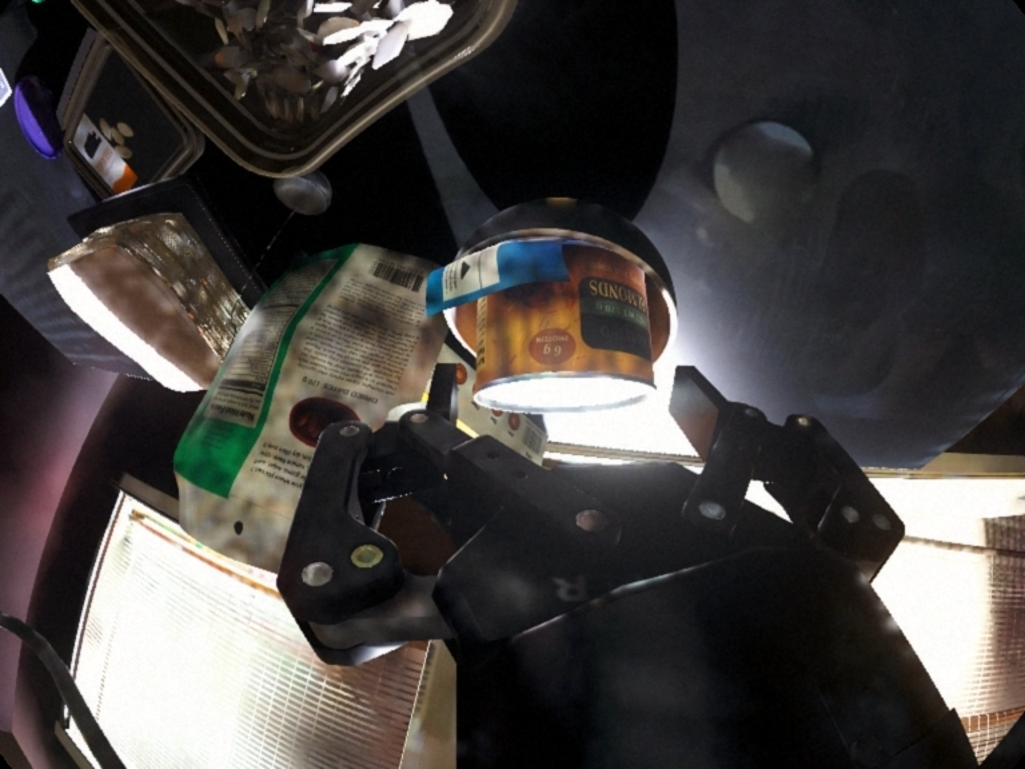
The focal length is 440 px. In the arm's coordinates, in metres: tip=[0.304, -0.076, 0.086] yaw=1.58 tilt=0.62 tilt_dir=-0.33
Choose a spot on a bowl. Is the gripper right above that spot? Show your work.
Bowl: at (541, 222)
Where the gripper would land: (578, 277)
Offset right in the image ≈ -0.021 m
Offset up in the image ≈ 0.041 m
Image right, in the arm's axes = (cos(yaw), sin(yaw)) = (cos(1.58), sin(1.58)) = (-0.009, 1.000)
Image up, in the arm's axes = (-sin(yaw), cos(yaw)) = (-1.000, -0.009)
Move = offset right × image right + offset up × image up = -0.021 × (-0.009, 1.000) + 0.041 × (-1.000, -0.009) = (-0.041, -0.021) m
Goal = tip + move = (0.304, -0.076) + (-0.041, -0.021) = (0.263, -0.097) m
Length of the move = √((-0.041)² + (-0.021)²) = 0.046 m
Lined up (within 0.02 m)? 0.046 ≥ 0.02, so no
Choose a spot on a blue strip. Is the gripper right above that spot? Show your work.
Blue strip: at (473, 271)
Where the gripper would land: (578, 277)
Offset right in the image ≈ -0.043 m
Offset up in the image ≈ 0.028 m
Image right, in the arm's axes = (cos(yaw), sin(yaw)) = (cos(1.58), sin(1.58)) = (-0.009, 1.000)
Image up, in the arm's axes = (-sin(yaw), cos(yaw)) = (-1.000, -0.009)
Move = offset right × image right + offset up × image up = -0.043 × (-0.009, 1.000) + 0.028 × (-1.000, -0.009) = (-0.028, -0.043) m
Goal = tip + move = (0.304, -0.076) + (-0.028, -0.043) = (0.276, -0.119) m
Length of the move = √((-0.028)² + (-0.043)²) = 0.051 m
Lined up (within 0.02 m)? 0.051 ≥ 0.02, so no
